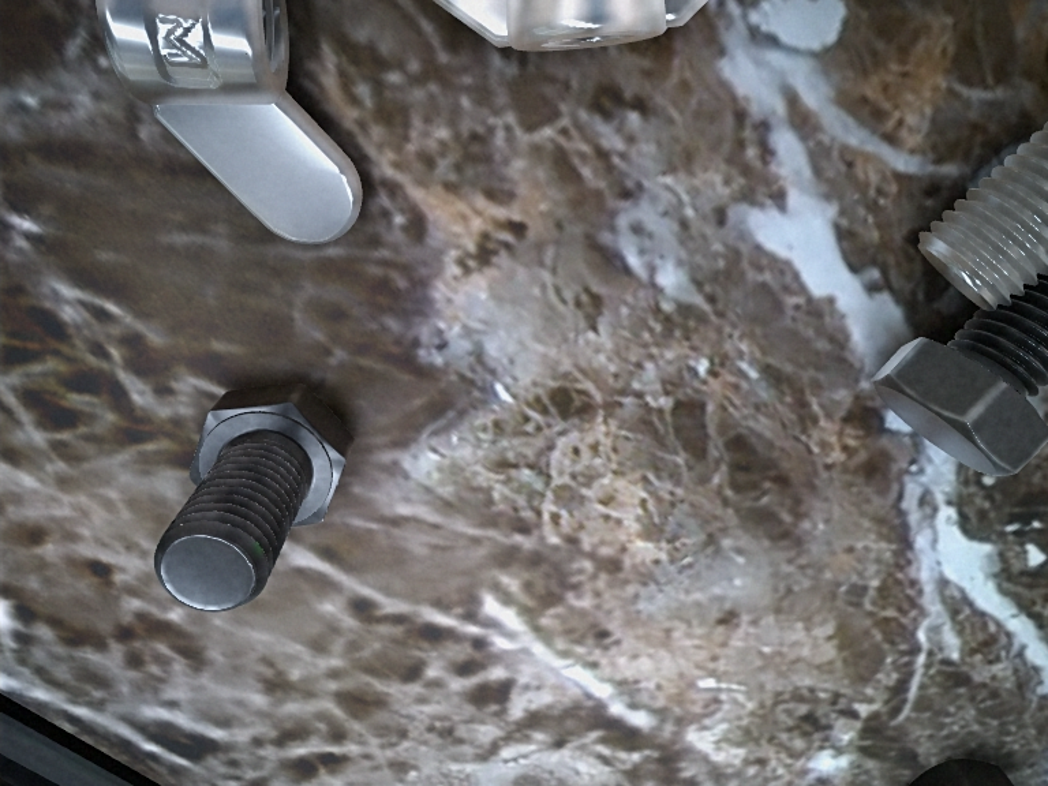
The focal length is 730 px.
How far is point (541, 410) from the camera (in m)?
0.118
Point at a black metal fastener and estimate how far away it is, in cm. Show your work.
Position in the image: (242, 457)
Opposite edges: (209, 612), (297, 383)
Span in pixels = √((297 − 209)² + (612 − 383)²) = 245 px
Physical span ≈ 3.6 cm
Distance from the camera = focal length × physical span / span in pixels = 730 × 3.6 / 245 = 10.7 cm
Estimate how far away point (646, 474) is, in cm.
12.4
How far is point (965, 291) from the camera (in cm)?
10.7
